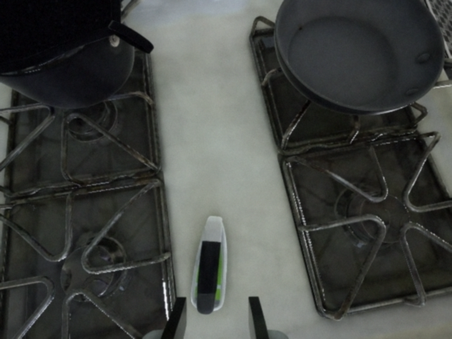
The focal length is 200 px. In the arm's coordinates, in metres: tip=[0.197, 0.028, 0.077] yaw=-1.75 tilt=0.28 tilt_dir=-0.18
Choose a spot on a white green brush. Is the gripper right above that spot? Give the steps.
White green brush: at (210, 277)
Where the gripper would land: (221, 273)
Gap right in the image ≈ -0.009 m
Gap up in the image ≈ 0.005 m
Image right, in the arm's axes = (cos(yaw), sin(yaw)) = (cos(-1.75), sin(-1.75)) = (-0.178, -0.984)
Image up, in the arm's axes = (-sin(yaw), cos(yaw)) = (0.984, -0.178)
Move = gap right × image right + gap up × image up = -0.009 × (-0.178, -0.984) + 0.005 × (0.984, -0.178) = (0.007, 0.008) m
New position = tip + move = (0.197, 0.028) + (0.007, 0.008) = (0.204, 0.036) m
Distance to move = √(0.007² + 0.008²) = 0.011 m
Lined up (within 0.02 m)? 0.011 < 0.02, so yes
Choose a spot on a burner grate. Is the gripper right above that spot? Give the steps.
Burner grate: at (157, 168)
Where the gripper would land: (221, 273)
Gap right in the image ≈ -0.091 m
Gap up in the image ≈ 0.131 m
Image right, in the arm's axes = (cos(yaw), sin(yaw)) = (cos(-1.75), sin(-1.75)) = (-0.178, -0.984)
Image up, in the arm's axes = (-sin(yaw), cos(yaw)) = (0.984, -0.178)
Move = gap right × image right + gap up × image up = -0.091 × (-0.178, -0.984) + 0.131 × (0.984, -0.178) = (0.145, 0.066) m
New position = tip + move = (0.197, 0.028) + (0.145, 0.066) = (0.342, 0.094) m
Distance to move = √(0.145² + 0.066²) = 0.159 m
Lined up (within 0.02 m)? 0.159 ≥ 0.02, so no
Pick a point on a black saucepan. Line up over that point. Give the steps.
Black saucepan: at (96, 60)
Where the gripper would land: (221, 273)
Gap right in the image ≈ -0.133 m
Gap up in the image ≈ 0.227 m
Image right, in the arm's axes = (cos(yaw), sin(yaw)) = (cos(-1.75), sin(-1.75)) = (-0.178, -0.984)
Image up, in the arm's axes = (-sin(yaw), cos(yaw)) = (0.984, -0.178)
Move = gap right × image right + gap up × image up = -0.133 × (-0.178, -0.984) + 0.227 × (0.984, -0.178) = (0.247, 0.090) m
New position = tip + move = (0.197, 0.028) + (0.247, 0.090) = (0.444, 0.118) m
Distance to move = √(0.247² + 0.090²) = 0.263 m
Lined up before moving (within 0.02 m)? 0.263 ≥ 0.02, so no
